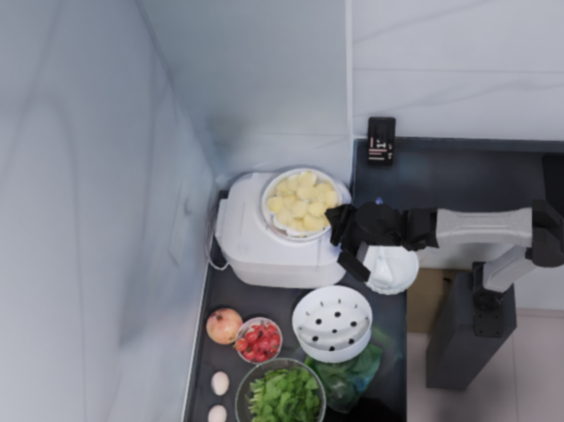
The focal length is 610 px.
Q: Is the white round container at (325, 301) more than 9 cm in width?
A: yes
Q: the black electronic gadget, width
In centimetres, please.
A: 7 cm
Q: Who is nearer to the camera, the black electronic gadget or the greens at (270, 401)?
A: the greens
Q: What's the camera's distance to the white round container at (325, 301), in centimetres?
A: 156 cm
